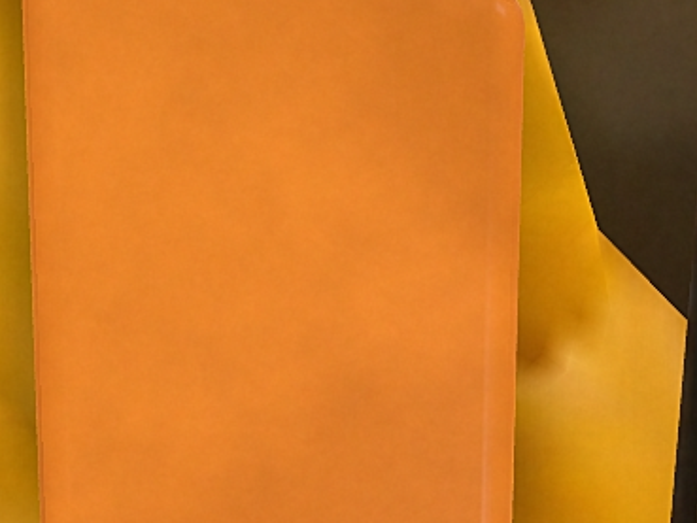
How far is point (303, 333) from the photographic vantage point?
0.080 meters

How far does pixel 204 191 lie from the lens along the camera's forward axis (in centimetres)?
7.9

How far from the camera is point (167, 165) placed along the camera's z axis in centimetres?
7.9

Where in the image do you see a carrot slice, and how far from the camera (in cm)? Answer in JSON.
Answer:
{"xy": [221, 354], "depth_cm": 8.1}

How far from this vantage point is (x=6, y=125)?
8.5 cm

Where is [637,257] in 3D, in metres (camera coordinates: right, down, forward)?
(0.016, 0.000, 0.112)

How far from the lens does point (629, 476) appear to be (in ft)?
0.323

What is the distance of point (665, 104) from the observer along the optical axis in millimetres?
111

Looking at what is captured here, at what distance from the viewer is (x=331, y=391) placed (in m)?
0.081

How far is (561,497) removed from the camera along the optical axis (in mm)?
100
